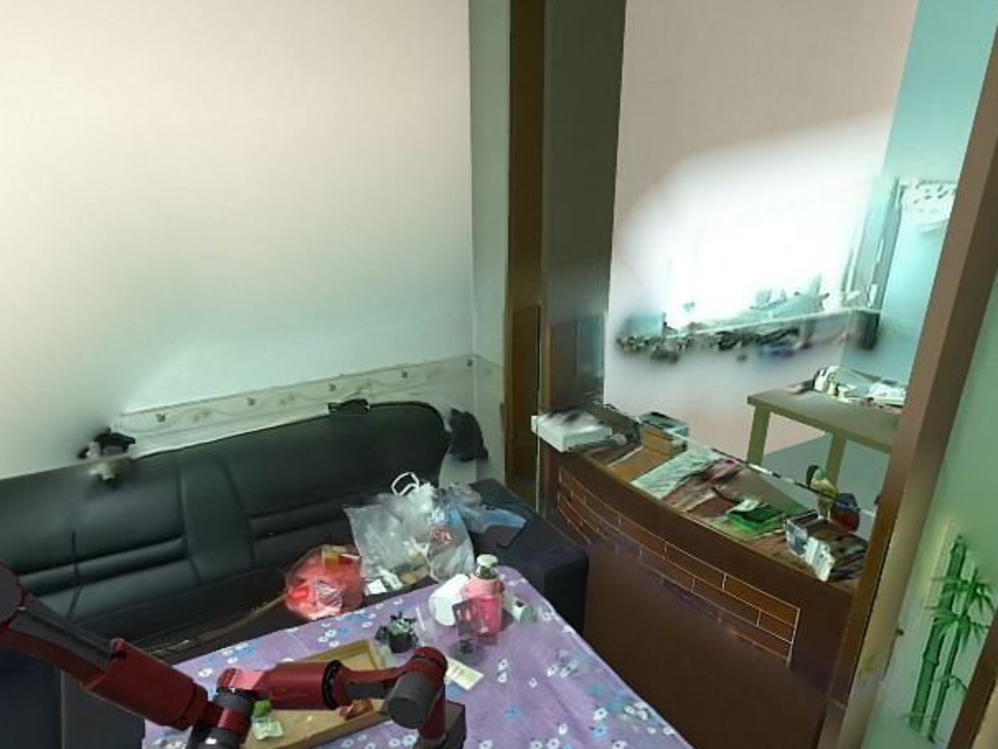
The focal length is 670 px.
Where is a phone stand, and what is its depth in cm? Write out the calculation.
Pixel: (472, 647)
Opposite edges: (466, 664), (471, 597)
Apparent size = sqrt((471 - 466)**2 + (664 - 597)**2) = 67 px
Real size ~ 14.5 cm
Depth = focal length * real size / apparent size = 670 * 14.5 / 67 = 145.0 cm
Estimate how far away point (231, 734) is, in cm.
98.0
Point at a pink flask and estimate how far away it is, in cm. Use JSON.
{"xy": [492, 596], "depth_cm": 150.0}
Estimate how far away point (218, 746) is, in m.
0.960
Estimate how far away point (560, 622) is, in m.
1.562
